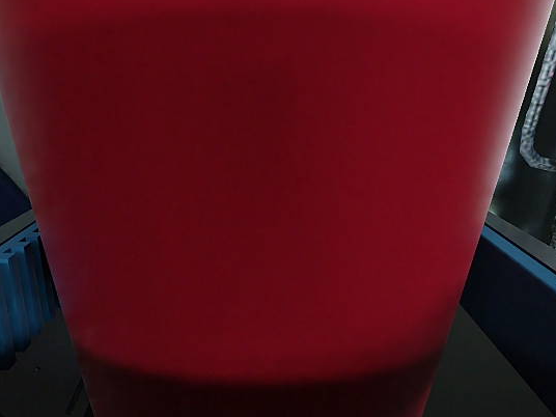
[request] Estimate depth: point (299, 57).
[reply] 2.9 cm.
[request] What depth would a depth sensor at the camera report for point (126, 192)?
[reply] 3.7 cm.
[request] Ranking point (1, 342) and point (45, 84) by distance from the camera, which comes out farther?
[reply] Point (1, 342).
[request] So which is further, point (301, 351) or point (31, 228)?
[reply] Point (31, 228).
[request] Distance of point (44, 36) from the lens?
[reply] 3.2 cm.
[request] Please compute the straight-line distance between point (44, 36) and point (299, 57).
[reply] 2.2 cm.
[request] From point (126, 192), how far is point (1, 342)?
[reply] 3.9 cm.
